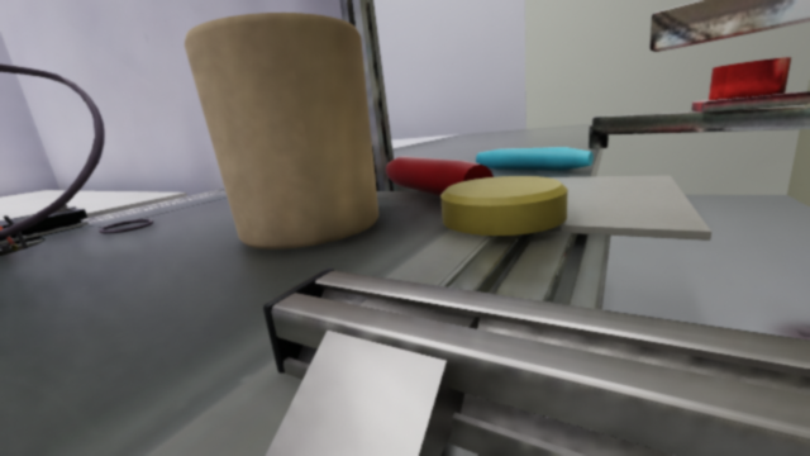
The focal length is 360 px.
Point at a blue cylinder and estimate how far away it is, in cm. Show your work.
Pixel: (514, 156)
Endpoints: (475, 158), (593, 158)
Size in pixels = 593 − 475 = 118 px
Real size ≈ 15.0 cm
Depth = focal length × real size / size in pixels = 360 × 15.0 / 118 = 45.8 cm
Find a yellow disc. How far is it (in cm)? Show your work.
Pixel: (476, 199)
Endpoints: (442, 205), (566, 205)
Size in pixels = 566 − 442 = 124 px
Real size ≈ 7.7 cm
Depth = focal length × real size / size in pixels = 360 × 7.7 / 124 = 22.4 cm
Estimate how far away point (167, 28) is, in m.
0.575
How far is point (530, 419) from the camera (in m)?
0.083
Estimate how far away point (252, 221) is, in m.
0.232
